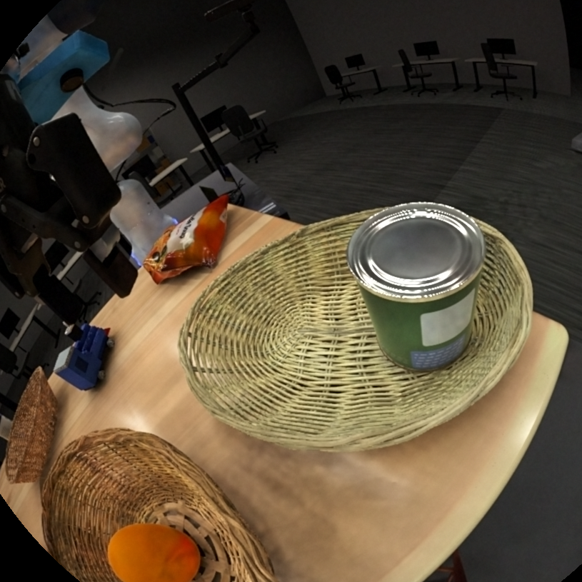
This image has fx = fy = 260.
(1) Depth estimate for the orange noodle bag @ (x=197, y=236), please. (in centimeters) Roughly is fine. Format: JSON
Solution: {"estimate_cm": 35}
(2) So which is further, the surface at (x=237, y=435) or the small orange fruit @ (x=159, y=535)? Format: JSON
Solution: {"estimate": "surface at (x=237, y=435)"}
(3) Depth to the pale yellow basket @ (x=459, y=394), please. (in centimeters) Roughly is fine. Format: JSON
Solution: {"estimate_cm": 10}
